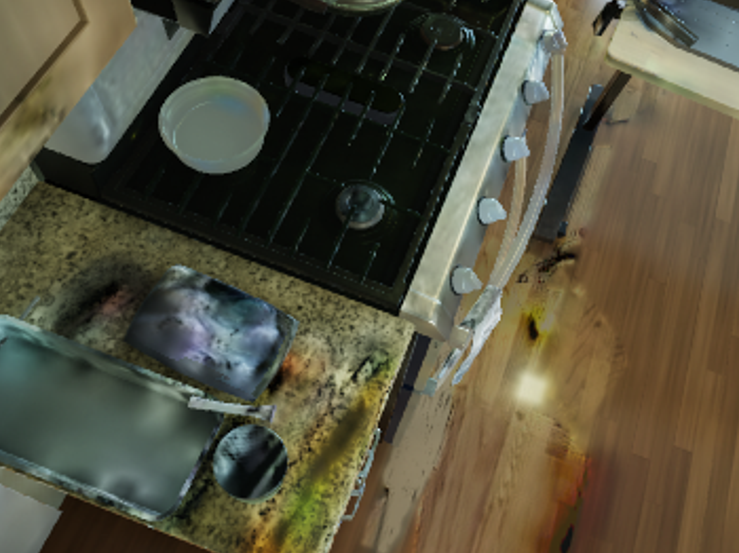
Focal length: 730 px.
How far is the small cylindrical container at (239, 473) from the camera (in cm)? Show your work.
True size ~ 9.7 cm
Opposite edges: (250, 424), (250, 504)
Apparent size = 504 - 424 = 80 px
Distance from the camera = focal length * true size / apparent size = 730 * 9.7 / 80 = 88.5 cm
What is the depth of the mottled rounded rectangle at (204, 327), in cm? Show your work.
True size ~ 22.1 cm
Opposite edges: (145, 298), (280, 366)
Apparent size = sqrt((280 - 145)**2 + (366 - 298)**2) = 151 px
Distance from the camera = focal length * true size / apparent size = 730 * 22.1 / 151 = 106.8 cm
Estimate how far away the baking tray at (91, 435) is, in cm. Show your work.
True size ~ 17.6 cm
Opposite edges: (69, 489), (113, 356)
Apparent size = sqrt((113 - 69)**2 + (489 - 356)**2) = 140 px
Distance from the camera = focal length * true size / apparent size = 730 * 17.6 / 140 = 91.8 cm
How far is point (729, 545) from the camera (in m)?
1.949
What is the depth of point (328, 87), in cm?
133.1
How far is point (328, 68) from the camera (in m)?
1.351
